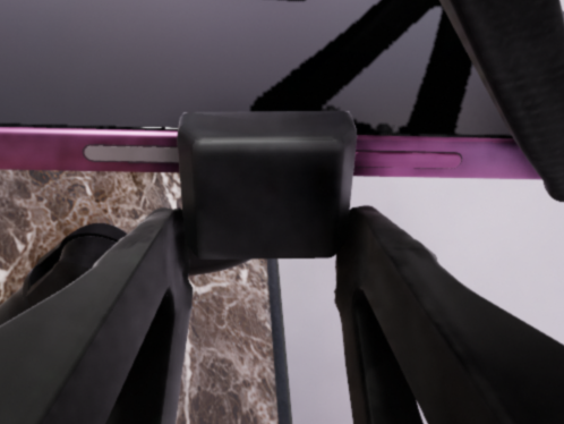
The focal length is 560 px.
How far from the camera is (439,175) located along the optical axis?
90mm

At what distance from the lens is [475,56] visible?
6.9 cm

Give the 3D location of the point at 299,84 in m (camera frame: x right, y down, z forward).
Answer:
(0.003, -0.022, 0.096)

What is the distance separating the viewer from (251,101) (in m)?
0.090

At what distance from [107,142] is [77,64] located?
25 mm

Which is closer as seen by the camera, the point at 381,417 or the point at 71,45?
the point at 381,417

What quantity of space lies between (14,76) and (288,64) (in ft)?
0.158

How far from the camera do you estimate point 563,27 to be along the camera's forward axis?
0.065 metres

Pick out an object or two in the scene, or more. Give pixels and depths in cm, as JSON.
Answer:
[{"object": "tall black phone stand", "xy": [293, 191], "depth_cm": 8.0}]

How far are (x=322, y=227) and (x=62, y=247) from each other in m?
0.088

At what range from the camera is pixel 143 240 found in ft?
0.234

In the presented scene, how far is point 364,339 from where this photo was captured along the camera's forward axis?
0.275 feet

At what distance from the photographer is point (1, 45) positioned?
0.331 feet

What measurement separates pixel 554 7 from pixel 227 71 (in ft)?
0.177

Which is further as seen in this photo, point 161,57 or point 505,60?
point 161,57

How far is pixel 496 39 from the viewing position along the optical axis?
65 millimetres

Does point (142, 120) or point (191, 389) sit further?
point (191, 389)

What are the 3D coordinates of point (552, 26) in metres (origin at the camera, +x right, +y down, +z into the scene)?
(0.031, -0.021, 0.065)
